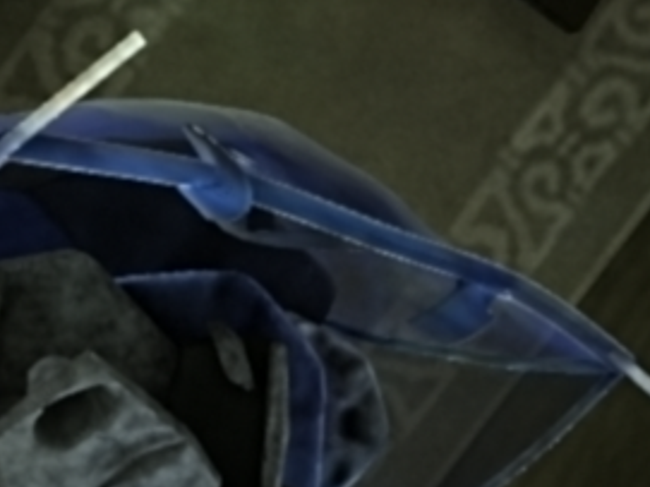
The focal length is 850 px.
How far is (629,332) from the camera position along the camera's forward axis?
1.05 metres

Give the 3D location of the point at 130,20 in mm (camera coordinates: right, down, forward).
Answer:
(-202, -230, 873)

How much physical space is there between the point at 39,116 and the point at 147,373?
163mm

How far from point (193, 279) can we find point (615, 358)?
0.664 feet

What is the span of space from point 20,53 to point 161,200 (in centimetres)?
43.5

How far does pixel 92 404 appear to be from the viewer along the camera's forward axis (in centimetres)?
30.7

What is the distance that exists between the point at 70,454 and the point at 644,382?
0.27 meters

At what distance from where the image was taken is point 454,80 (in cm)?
96.3

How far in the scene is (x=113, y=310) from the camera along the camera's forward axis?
15.78 inches

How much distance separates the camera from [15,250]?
1.591ft

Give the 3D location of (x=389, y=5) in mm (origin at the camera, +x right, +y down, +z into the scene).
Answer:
(66, -253, 937)

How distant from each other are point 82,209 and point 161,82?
0.42 m

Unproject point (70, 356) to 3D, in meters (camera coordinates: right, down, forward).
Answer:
(-0.123, 0.054, 0.399)

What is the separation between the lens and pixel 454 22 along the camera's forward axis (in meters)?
0.96

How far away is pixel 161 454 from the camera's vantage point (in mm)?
310

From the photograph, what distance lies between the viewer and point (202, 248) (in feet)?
1.66

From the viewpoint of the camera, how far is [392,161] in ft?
3.13
